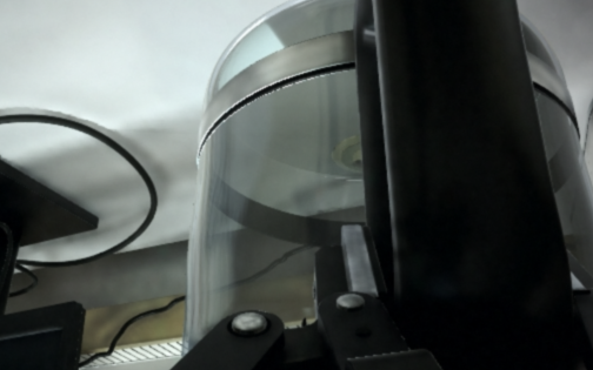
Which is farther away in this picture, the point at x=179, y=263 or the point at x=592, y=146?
point at x=179, y=263
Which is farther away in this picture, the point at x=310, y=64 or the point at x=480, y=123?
point at x=310, y=64
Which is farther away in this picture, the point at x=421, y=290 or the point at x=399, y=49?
point at x=399, y=49
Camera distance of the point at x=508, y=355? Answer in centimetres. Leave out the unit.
10.8
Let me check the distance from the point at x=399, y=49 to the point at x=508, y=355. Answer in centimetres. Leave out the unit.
6.2
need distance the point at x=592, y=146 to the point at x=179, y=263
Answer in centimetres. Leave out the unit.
63.1
